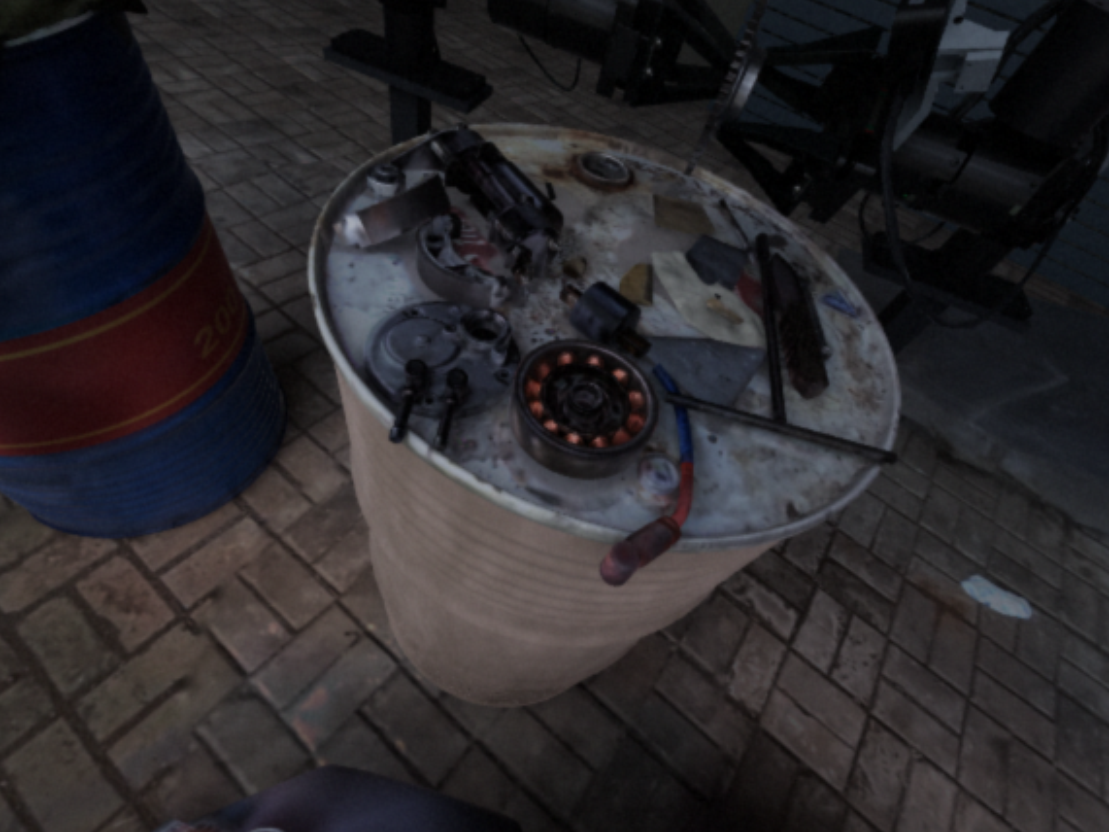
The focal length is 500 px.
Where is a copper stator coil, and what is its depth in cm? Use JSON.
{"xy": [591, 418], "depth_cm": 36.2}
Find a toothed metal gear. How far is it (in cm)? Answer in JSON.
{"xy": [748, 65], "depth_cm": 33.7}
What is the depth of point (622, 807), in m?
0.95
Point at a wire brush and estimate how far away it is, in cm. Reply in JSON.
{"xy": [787, 284], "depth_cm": 53.7}
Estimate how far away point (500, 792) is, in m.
0.93
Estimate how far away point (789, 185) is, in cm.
37.2
